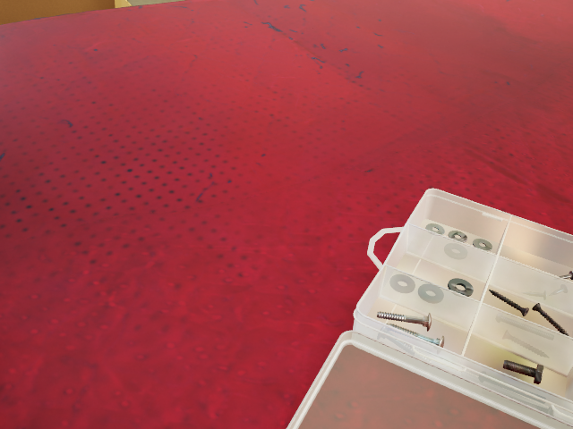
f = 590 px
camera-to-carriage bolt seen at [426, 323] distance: 0.34 m
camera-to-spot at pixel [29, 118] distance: 0.51 m
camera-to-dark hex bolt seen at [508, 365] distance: 0.33 m
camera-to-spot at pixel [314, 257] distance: 0.40 m
